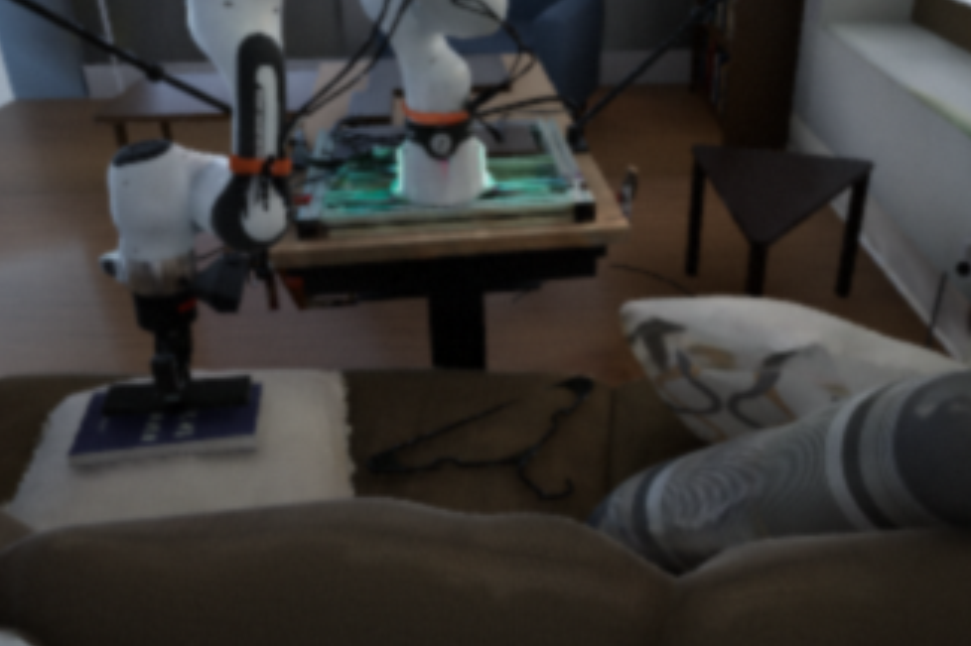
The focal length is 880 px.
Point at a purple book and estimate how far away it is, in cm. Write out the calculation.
Position in the image: (150, 442)
Edge pixels: (78, 430), (258, 414)
Apparent size = sqrt((258 - 78)**2 + (430 - 414)**2) = 181 px
True size ~ 22.7 cm
Depth = focal length * true size / apparent size = 880 * 22.7 / 181 = 110.4 cm
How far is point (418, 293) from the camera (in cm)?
199.1
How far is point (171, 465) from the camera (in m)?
1.108
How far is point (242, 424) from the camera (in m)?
1.162
